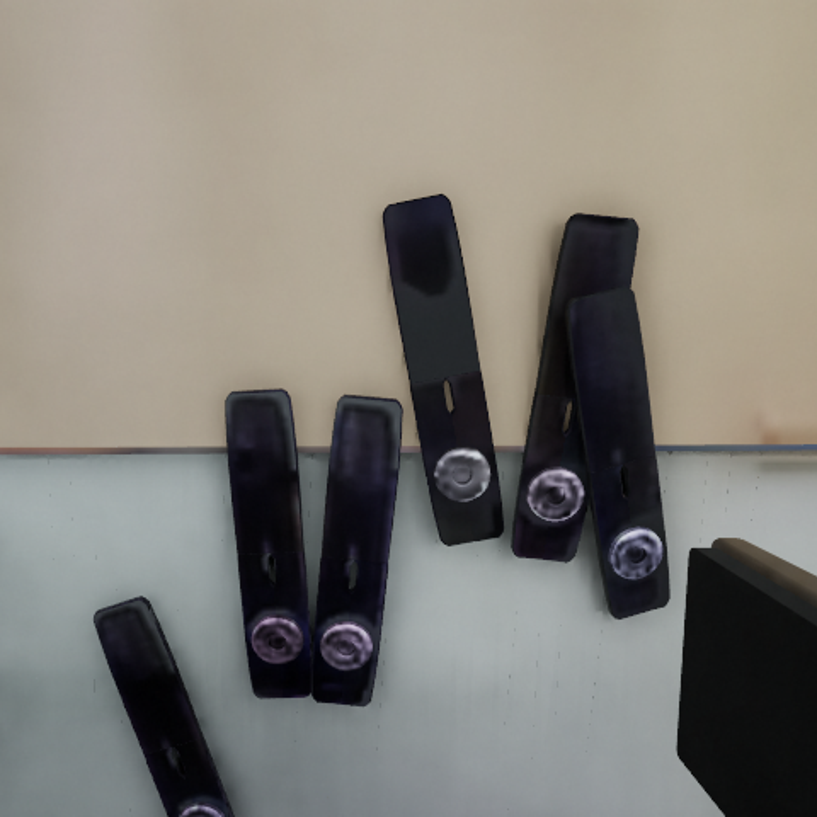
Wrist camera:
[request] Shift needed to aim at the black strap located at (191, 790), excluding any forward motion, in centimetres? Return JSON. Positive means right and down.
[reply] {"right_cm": -4.2, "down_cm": 10.1}
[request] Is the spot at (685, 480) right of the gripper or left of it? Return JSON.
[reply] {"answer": "right"}
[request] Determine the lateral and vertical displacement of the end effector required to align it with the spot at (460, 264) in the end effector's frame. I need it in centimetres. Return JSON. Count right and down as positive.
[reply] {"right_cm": 3.3, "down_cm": -5.6}
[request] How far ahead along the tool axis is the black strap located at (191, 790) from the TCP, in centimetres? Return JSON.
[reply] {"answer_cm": 12.0}
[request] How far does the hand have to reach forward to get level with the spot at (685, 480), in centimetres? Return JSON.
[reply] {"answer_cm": 11.5}
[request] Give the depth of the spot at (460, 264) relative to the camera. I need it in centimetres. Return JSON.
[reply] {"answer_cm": 19.4}
